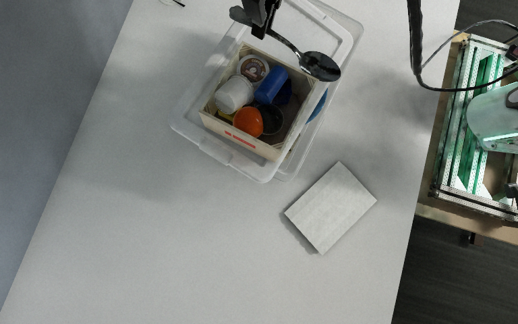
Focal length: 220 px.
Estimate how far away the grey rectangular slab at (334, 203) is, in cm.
48.6
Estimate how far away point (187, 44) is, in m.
0.51
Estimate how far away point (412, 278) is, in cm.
152.1
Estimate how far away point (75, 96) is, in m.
0.44
